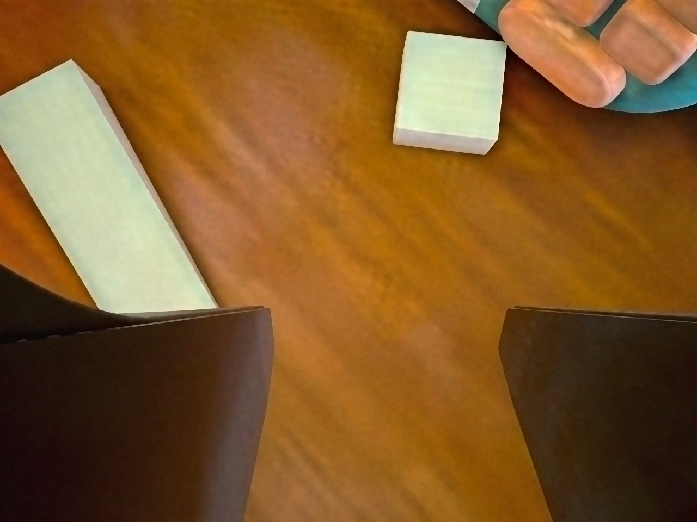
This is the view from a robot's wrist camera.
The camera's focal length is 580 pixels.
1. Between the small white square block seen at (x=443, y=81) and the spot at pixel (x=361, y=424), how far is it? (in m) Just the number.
0.101
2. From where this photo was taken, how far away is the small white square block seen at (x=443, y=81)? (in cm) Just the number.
16.6
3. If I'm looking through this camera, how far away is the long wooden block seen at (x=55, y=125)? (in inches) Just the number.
6.4
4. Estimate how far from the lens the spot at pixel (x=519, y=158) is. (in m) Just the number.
0.179
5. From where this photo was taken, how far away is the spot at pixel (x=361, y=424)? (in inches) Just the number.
6.7
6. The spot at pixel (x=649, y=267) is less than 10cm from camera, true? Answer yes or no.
no
